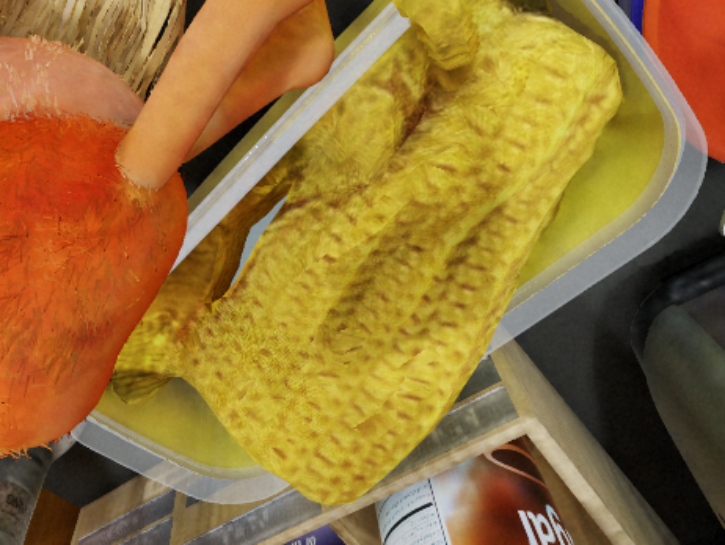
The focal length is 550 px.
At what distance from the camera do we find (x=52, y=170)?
110 millimetres

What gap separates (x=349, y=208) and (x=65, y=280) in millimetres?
89

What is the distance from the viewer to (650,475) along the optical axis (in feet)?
1.346

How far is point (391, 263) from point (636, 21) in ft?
0.331

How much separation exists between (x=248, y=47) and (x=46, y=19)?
0.401 ft

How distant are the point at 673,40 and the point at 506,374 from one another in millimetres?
137

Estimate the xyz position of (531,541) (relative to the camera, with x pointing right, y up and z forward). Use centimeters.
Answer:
(5.9, -9.7, 22.0)

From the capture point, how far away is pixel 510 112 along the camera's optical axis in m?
0.166

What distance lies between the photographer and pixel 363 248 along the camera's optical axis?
0.570ft

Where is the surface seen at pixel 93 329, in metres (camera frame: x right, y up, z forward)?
(-0.062, -0.013, 0.121)

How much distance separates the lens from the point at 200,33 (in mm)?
108

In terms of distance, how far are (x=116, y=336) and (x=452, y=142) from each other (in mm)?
109

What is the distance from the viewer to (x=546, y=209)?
0.194 meters

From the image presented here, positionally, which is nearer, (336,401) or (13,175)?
(13,175)

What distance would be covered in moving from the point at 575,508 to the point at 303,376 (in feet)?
0.712

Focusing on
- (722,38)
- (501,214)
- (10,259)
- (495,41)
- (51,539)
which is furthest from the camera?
(51,539)

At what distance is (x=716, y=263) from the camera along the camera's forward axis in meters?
0.266

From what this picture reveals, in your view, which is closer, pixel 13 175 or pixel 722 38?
pixel 13 175

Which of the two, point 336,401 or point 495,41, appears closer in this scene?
point 495,41

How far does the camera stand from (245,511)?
0.889 ft

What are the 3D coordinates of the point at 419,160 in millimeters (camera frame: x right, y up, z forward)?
(16, 33, 168)

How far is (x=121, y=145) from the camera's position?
0.387 ft

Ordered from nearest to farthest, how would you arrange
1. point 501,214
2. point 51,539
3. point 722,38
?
point 501,214, point 722,38, point 51,539
